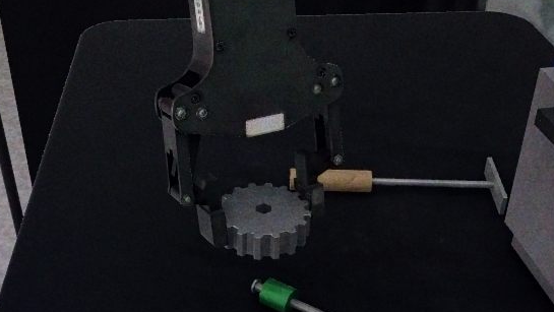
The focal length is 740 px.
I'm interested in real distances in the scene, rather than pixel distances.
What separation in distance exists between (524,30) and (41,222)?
0.672 m

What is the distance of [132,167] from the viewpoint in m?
0.688

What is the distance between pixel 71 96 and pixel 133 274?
313 millimetres

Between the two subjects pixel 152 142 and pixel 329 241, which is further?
pixel 152 142

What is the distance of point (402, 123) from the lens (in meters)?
0.765

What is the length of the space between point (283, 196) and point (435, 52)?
587mm

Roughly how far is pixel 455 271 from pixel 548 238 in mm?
84

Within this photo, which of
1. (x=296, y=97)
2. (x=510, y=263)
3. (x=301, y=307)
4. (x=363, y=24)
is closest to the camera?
(x=296, y=97)

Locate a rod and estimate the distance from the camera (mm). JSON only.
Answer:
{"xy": [282, 302], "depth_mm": 518}

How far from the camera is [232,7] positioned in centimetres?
32.6

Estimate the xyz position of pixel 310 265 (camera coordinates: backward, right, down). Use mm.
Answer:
(-574, 26, 86)

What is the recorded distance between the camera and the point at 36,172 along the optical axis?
1403 mm

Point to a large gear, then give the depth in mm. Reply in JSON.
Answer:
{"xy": [263, 231], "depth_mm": 356}

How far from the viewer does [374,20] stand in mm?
999

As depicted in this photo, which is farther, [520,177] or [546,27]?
[546,27]

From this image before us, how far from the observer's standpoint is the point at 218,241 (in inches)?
13.99

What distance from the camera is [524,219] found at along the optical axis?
0.543 meters

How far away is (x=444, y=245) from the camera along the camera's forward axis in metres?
0.598

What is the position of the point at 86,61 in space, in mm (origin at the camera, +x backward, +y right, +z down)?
(-880, -228, -113)
